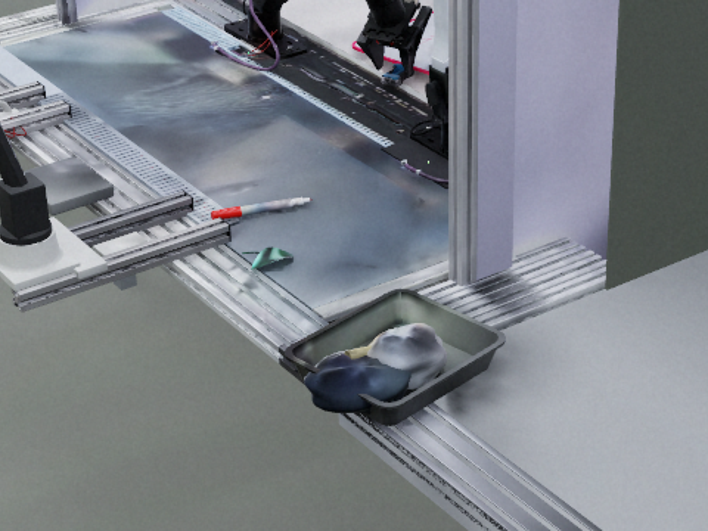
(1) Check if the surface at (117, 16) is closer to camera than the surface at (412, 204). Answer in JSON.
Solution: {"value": false}
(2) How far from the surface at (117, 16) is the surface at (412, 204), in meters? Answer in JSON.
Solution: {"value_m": 1.0}
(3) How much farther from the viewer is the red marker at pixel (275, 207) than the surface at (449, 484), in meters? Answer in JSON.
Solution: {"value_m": 0.6}
